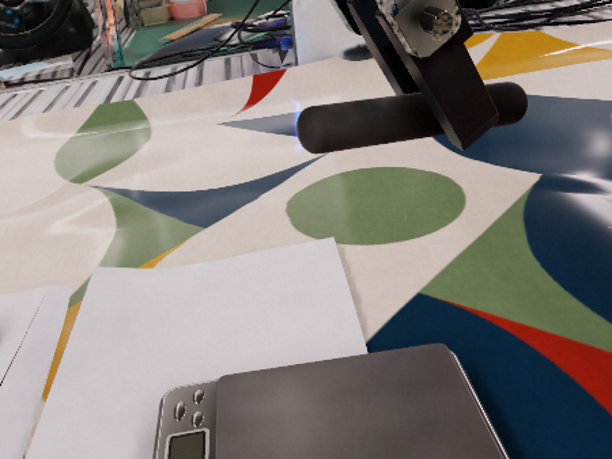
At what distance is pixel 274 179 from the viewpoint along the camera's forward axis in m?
0.485

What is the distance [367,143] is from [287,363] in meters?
0.124

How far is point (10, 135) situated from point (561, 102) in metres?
0.567

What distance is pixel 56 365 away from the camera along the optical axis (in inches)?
12.06

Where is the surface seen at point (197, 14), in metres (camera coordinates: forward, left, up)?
(1.614, 0.284, 0.564)

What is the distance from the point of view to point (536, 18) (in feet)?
2.803

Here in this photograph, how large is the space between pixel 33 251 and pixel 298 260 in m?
0.198

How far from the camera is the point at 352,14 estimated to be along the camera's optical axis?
20.9cm

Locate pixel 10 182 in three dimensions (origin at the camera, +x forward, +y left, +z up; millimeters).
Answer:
(557, 276, 44)

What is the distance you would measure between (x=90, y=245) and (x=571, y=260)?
1.000 feet

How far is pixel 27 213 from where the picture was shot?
48.2 centimetres

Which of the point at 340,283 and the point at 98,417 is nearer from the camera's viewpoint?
the point at 98,417

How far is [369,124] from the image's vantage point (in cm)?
20.6

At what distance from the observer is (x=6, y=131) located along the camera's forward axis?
0.683 meters

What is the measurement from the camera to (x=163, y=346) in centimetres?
30.7

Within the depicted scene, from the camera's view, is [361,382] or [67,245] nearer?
[361,382]

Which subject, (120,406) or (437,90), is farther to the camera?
(120,406)
